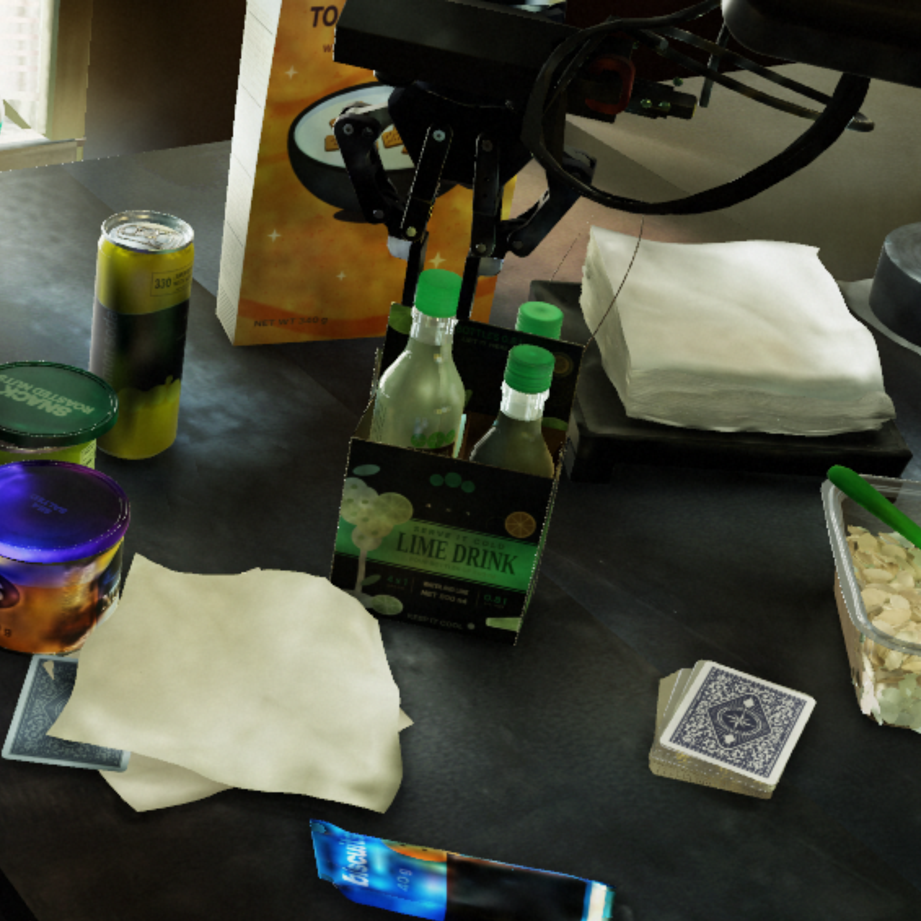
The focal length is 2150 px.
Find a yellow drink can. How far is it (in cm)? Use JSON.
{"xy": [147, 310], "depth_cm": 126.2}
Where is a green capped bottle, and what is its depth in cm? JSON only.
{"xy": [437, 396], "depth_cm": 114.5}
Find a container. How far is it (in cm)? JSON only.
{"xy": [46, 400], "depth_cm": 123.5}
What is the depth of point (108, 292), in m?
1.26
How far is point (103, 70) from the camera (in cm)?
228.7
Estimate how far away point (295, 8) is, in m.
1.34
